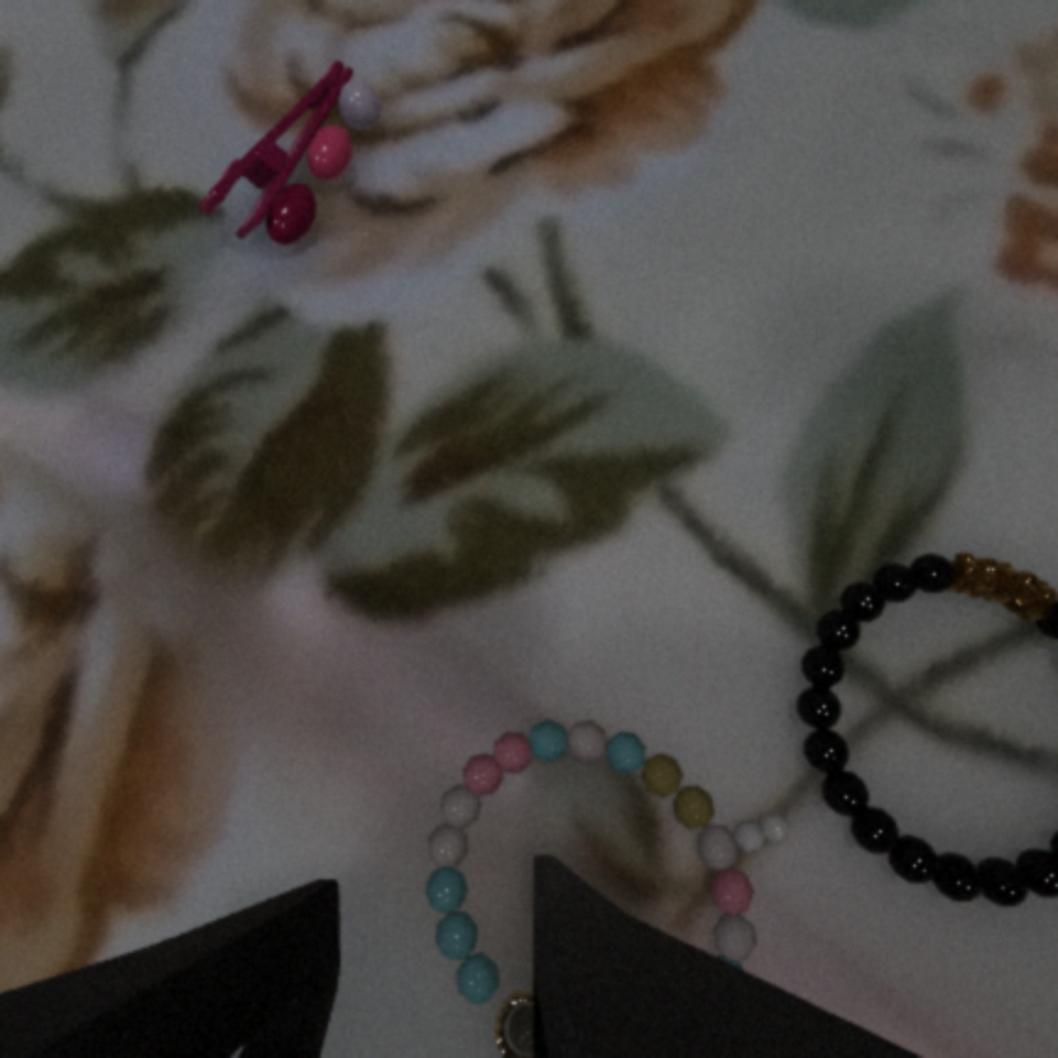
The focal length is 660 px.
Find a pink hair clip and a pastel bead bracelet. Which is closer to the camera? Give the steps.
Pink hair clip: at (295, 209), depth: about 14.9 cm
Pastel bead bracelet: at (544, 745), depth: about 12.0 cm
Compare the depths: 12.0 < 14.9
Closer to the camera: pastel bead bracelet
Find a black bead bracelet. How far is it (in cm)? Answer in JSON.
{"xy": [1022, 586], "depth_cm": 12.6}
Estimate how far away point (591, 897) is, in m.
0.063
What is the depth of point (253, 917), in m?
0.068
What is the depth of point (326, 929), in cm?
8.4
